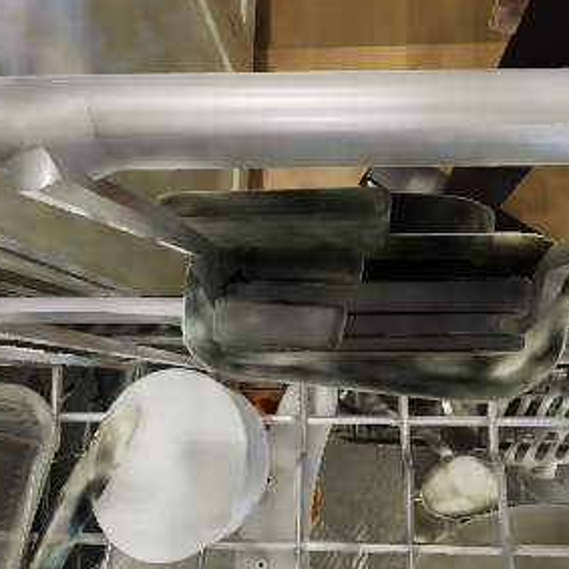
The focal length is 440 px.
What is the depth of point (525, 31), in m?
0.343
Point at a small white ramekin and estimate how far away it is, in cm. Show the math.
Pixel: (187, 421)
Edge pixels: (173, 560), (194, 370)
Span in the image = √((194 − 173)² + (560 − 370)²) = 191 px
Physical span ≈ 7.0 cm
Distance from the camera = focal length × physical span / span in the image = 440 × 7.0 / 191 = 16.1 cm
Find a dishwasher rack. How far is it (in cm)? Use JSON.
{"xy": [362, 298], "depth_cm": 6.1}
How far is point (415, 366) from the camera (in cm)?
6.7
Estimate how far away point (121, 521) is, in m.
0.171
